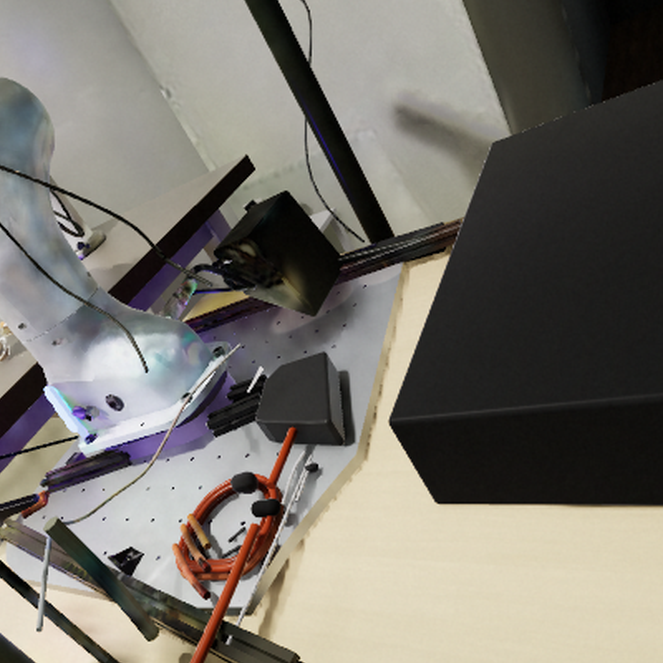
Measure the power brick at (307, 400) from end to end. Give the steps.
Real span ≈ 8.2 cm
Endpoints: (258, 405), (341, 397)
Span in pixels = √((341 - 258)² + (405 - 397)²) = 83 px
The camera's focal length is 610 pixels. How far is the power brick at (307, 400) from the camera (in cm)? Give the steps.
Depth = focal length × real span / span in pixels = 610 × 8.2 / 83 = 60.3 cm
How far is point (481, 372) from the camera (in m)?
0.397
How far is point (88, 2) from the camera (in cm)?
184.3
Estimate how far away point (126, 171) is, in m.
1.850
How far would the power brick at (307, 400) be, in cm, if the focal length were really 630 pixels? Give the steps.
Depth = focal length × real span / span in pixels = 630 × 8.2 / 83 = 62.2 cm
